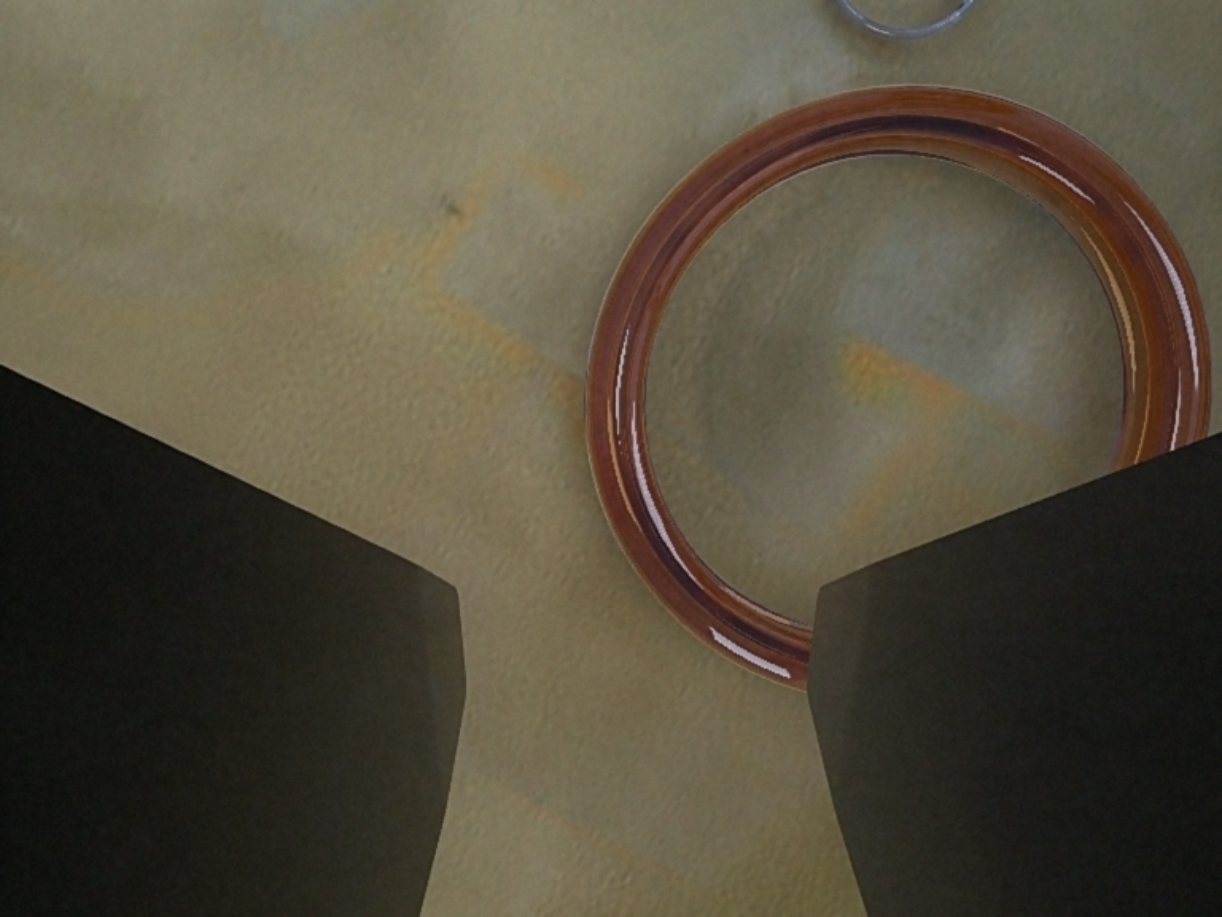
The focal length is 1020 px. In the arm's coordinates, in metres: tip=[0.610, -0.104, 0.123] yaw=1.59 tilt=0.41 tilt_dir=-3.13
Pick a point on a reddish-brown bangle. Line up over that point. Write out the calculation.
Reddish-brown bangle: at (1143, 296)
Going straight down, the gripper lands at: (629, 553)
Error right in the image ≈ 0.061 m
Error up in the image ≈ 0.030 m
Image right, in the arm's axes = (cos(yaw), sin(yaw)) = (cos(1.59), sin(1.59)) = (-0.019, 1.000)
Image up, in the arm's axes = (-sin(yaw), cos(yaw)) = (-1.000, -0.019)
Move = error right × image right + error up × image up = 0.061 × (-0.019, 1.000) + 0.030 × (-1.000, -0.019) = (-0.031, 0.060) m
Target = tip + move = (0.610, -0.104) + (-0.031, 0.060) = (0.579, -0.044) m
Distance to move = √((-0.031)² + 0.060²) = 0.068 m
Lined up before the move (within 0.02 m)? 0.068 ≥ 0.02, so no
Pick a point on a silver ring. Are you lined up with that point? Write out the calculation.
Silver ring: at (840, 3)
Going straight down, the gripper lands at: (629, 553)
Error right in the image ≈ 0.026 m
Error up in the image ≈ 0.066 m
Image right, in the arm's axes = (cos(yaw), sin(yaw)) = (cos(1.59), sin(1.59)) = (-0.019, 1.000)
Image up, in the arm's axes = (-sin(yaw), cos(yaw)) = (-1.000, -0.019)
Move = error right × image right + error up × image up = 0.026 × (-0.019, 1.000) + 0.066 × (-1.000, -0.019) = (-0.066, 0.025) m
Target = tip + move = (0.610, -0.104) + (-0.066, 0.025) = (0.544, -0.079) m
Distance to move = √((-0.066)² + 0.025²) = 0.071 m
Lined up (within 0.02 m)? 0.071 ≥ 0.02, so no
